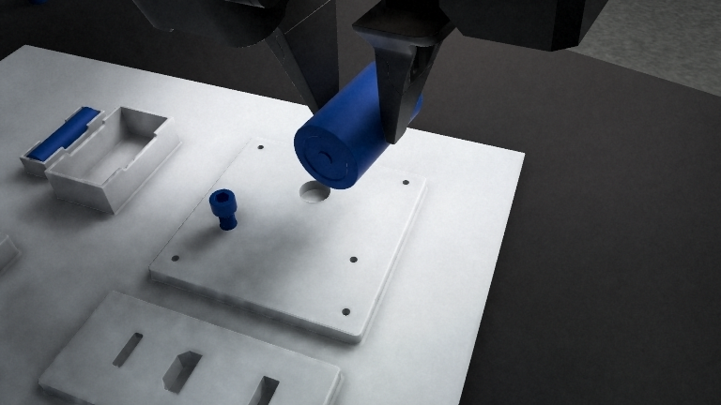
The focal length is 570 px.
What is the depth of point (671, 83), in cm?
40.9
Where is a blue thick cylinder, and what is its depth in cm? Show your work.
Position in the image: (356, 137)
Opposite edges: (327, 102), (378, 157)
Size in pixels = √((378 − 327)² + (157 − 102)²) = 75 px
True size ≈ 3.2 cm
Depth = focal length × true size / size in pixels = 570 × 3.2 / 75 = 24.3 cm
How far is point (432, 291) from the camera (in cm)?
27.6
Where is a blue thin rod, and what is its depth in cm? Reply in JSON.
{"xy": [60, 137], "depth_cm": 34.0}
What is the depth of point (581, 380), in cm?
25.1
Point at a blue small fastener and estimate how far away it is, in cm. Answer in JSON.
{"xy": [222, 207], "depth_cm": 28.1}
